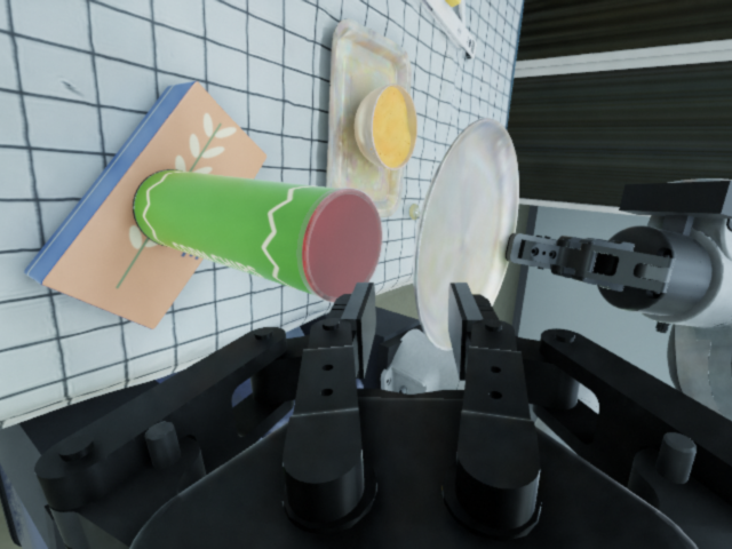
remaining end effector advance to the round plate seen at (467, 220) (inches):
3.9
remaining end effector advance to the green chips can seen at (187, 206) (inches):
4.7
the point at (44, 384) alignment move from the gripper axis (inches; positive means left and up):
+12.0, -5.1
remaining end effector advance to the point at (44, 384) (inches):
4.6
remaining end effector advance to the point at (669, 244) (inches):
6.6
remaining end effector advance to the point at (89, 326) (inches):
6.0
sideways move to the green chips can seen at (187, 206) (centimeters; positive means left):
+15.6
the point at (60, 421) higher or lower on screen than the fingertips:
lower
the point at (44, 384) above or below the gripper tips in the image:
below
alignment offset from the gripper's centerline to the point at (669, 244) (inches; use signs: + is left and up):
-8.0, -0.5
